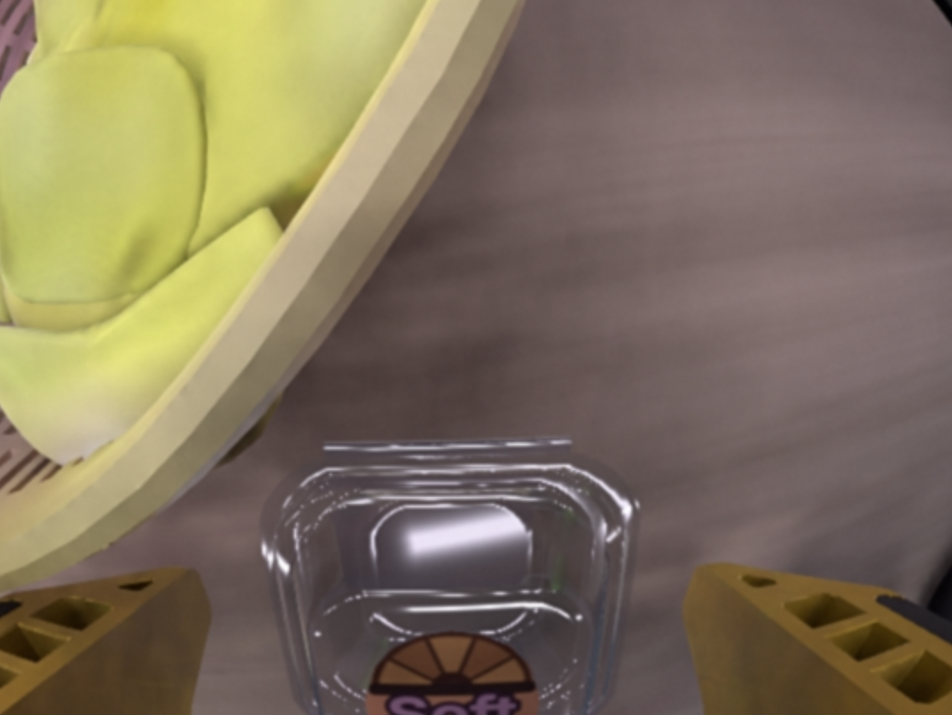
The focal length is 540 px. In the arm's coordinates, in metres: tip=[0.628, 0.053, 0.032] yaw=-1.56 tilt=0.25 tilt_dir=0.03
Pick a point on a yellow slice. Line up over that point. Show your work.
Yellow slice: pixel (61, 217)
Where the gripper would land: (444, 514)
Offset right in the picture ≈ -0.067 m
Offset up in the picture ≈ 0.072 m
Picture right, in the arm's axes = (cos(yaw), sin(yaw)) = (cos(-1.56), sin(-1.56)) = (0.011, -1.000)
Picture up, in the arm's axes = (-sin(yaw), cos(yaw)) = (1.000, 0.011)
Move = offset right * picture right + offset up * picture up = -0.067 * (0.011, -1.000) + 0.072 * (1.000, 0.011) = (0.071, 0.068) m
Target = tip + move = (0.628, 0.053) + (0.071, 0.068) = (0.699, 0.121) m
Distance to move = sqrt(0.071^2 + 0.068^2) = 0.098 m
Lined up before the move (within 0.02 m)? 0.098 >= 0.02, so no
